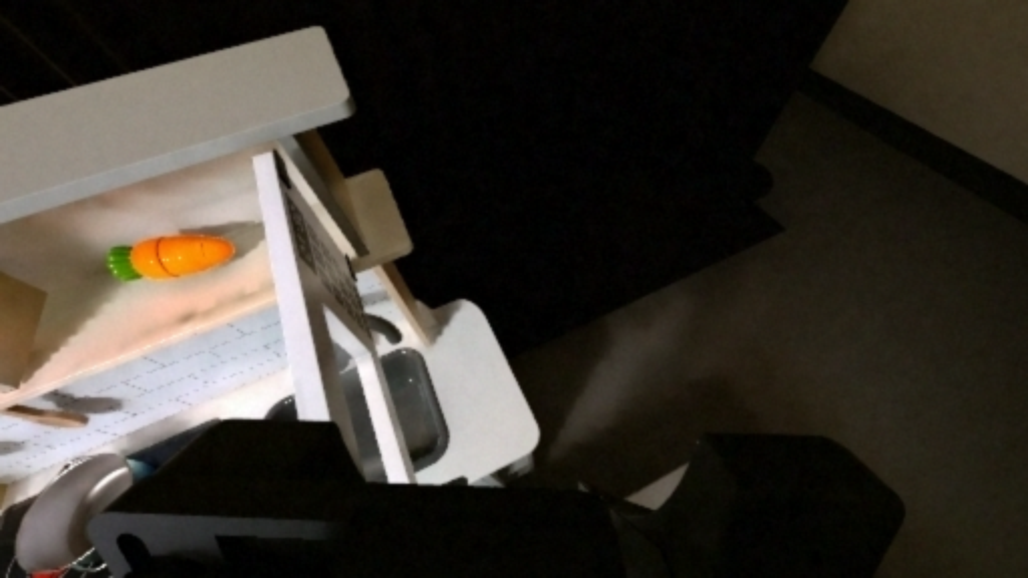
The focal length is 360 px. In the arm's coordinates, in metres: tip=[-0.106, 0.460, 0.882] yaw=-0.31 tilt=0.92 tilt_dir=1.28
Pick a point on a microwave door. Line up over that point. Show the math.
Microwave door: pixel (302, 265)
Spot straight below the gripper: (536, 508)
Error right in the picture ~ -0.113 m
Error up in the picture ~ 0.095 m
Picture right, in the arm's axes = (cos(yaw), sin(yaw)) = (cos(-0.31), sin(-0.31)) = (0.952, -0.305)
Picture up, in the arm's axes = (-sin(yaw), cos(yaw)) = (0.305, 0.952)
Move = error right * picture right + error up * picture up = -0.113 * (0.952, -0.305) + 0.095 * (0.305, 0.952) = (-0.079, 0.125) m
Goal = tip + move = (-0.106, 0.460) + (-0.079, 0.125) = (-0.185, 0.585) m
Distance to move = sqrt((-0.079)**2 + 0.125**2) = 0.148 m
Lined up to begin with (within 0.02 m)? 0.148 >= 0.02, so no
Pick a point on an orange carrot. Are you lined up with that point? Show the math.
Orange carrot: pixel (181, 259)
Spot straight below the gripper: (536, 508)
Error right in the picture ~ -0.297 m
Error up in the picture ~ 0.165 m
Picture right, in the arm's axes = (cos(yaw), sin(yaw)) = (cos(-0.31), sin(-0.31)) = (0.952, -0.305)
Picture up, in the arm's axes = (-sin(yaw), cos(yaw)) = (0.305, 0.952)
Move = error right * picture right + error up * picture up = -0.297 * (0.952, -0.305) + 0.165 * (0.305, 0.952) = (-0.232, 0.248) m
Goal = tip + move = (-0.106, 0.460) + (-0.232, 0.248) = (-0.338, 0.708) m
Distance to move = sqrt((-0.232)**2 + 0.248**2) = 0.340 m
Lined up (within 0.02 m)? 0.340 >= 0.02, so no
